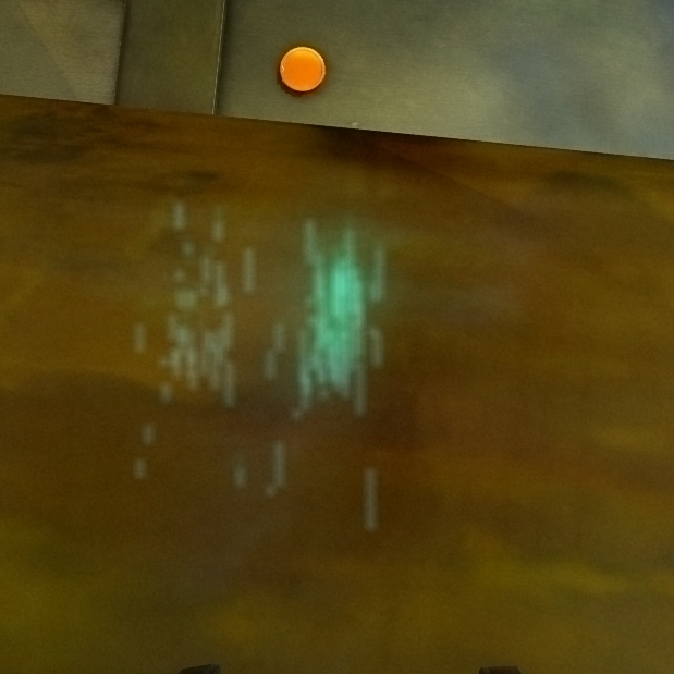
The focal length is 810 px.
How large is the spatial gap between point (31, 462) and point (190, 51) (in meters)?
0.396

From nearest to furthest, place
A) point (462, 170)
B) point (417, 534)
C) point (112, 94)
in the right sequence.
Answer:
point (417, 534), point (462, 170), point (112, 94)

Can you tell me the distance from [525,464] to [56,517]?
151mm

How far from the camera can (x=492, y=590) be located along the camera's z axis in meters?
0.235

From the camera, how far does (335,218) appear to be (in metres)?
0.377

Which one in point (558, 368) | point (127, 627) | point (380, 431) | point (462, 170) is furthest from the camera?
point (462, 170)

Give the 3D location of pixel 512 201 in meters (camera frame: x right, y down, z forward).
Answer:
(0.086, -0.066, 0.399)

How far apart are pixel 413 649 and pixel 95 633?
8.6cm

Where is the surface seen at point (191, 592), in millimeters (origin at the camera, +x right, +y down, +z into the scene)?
(-41, 72, 229)

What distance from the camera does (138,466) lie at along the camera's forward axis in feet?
0.857

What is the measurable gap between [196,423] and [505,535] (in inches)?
4.28

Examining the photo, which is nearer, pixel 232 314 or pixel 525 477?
pixel 525 477

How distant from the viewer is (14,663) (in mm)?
210

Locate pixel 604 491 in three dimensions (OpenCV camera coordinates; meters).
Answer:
(0.089, 0.051, 0.266)

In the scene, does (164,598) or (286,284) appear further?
(286,284)

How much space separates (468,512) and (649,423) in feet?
0.272

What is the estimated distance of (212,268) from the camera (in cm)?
34.2

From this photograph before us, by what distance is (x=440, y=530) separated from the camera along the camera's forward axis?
250 millimetres

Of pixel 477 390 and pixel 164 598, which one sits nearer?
pixel 164 598

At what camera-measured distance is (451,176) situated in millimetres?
413

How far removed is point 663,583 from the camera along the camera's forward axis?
241 mm

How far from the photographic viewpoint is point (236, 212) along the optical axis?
375 mm

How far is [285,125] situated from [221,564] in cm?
27.4
